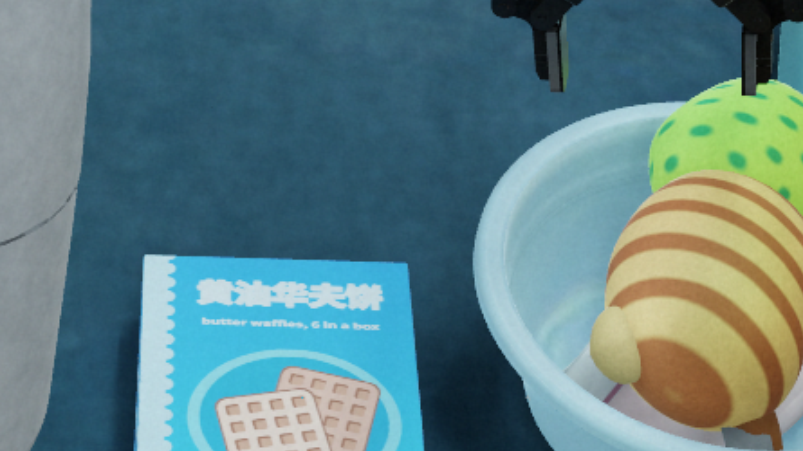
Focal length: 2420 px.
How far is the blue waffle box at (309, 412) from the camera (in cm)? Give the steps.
Physical size ≈ 13.8 cm
Endpoints: (135, 406), (420, 416)
Size in pixels = √((420 − 135)² + (416 − 406)²) = 285 px
Distance = focal length × physical size / size in pixels = 2420 × 13.8 / 285 = 117.2 cm
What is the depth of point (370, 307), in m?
1.22
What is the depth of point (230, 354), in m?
1.19
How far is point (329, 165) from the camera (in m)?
1.35
